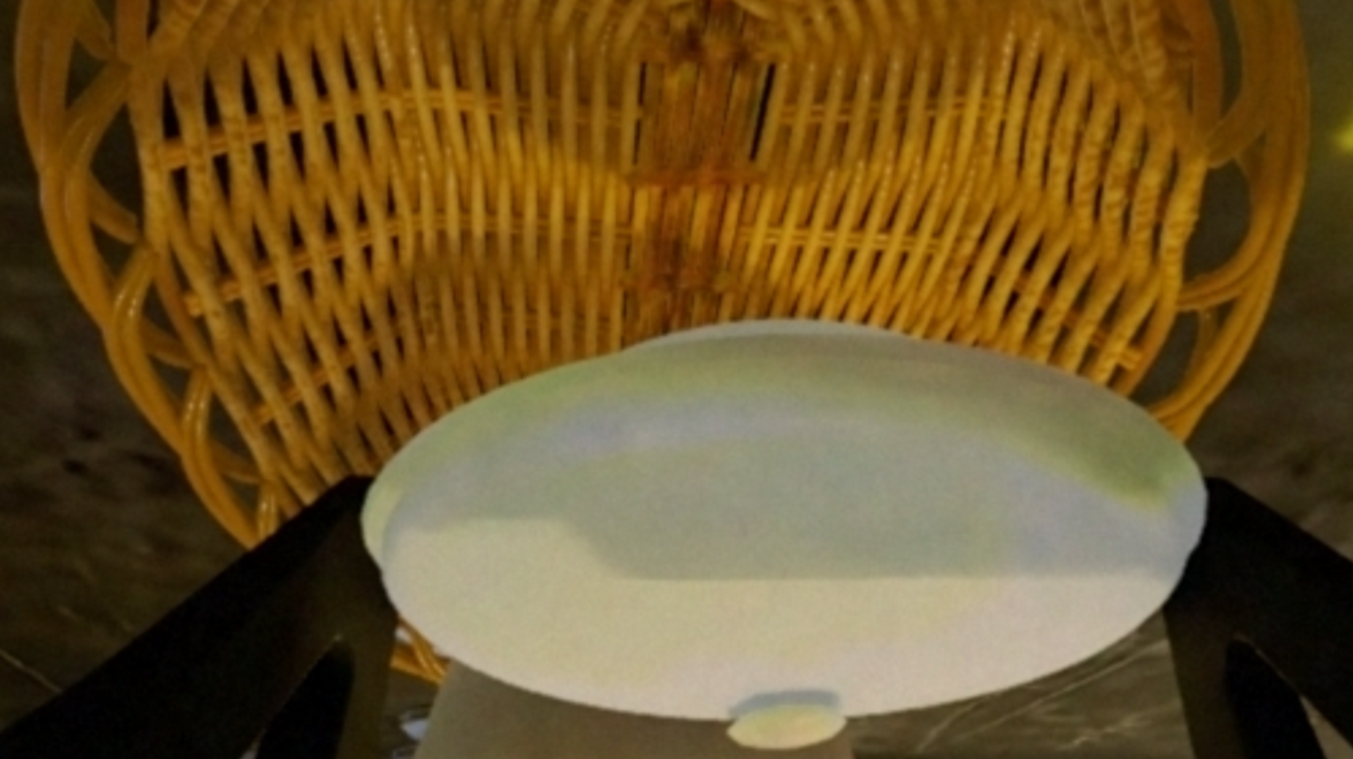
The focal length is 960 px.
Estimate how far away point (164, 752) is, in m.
0.06
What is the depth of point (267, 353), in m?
0.16
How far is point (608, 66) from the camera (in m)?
0.14
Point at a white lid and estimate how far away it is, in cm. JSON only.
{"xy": [530, 562], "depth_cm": 8.6}
